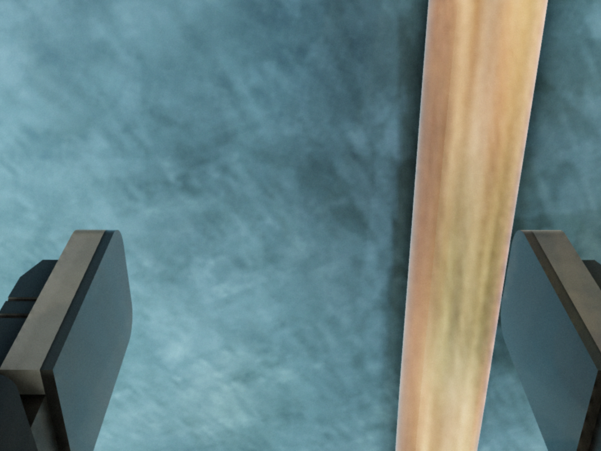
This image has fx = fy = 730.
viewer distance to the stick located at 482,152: 16 centimetres.
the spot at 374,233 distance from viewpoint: 20 centimetres.
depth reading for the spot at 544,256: 11 centimetres.
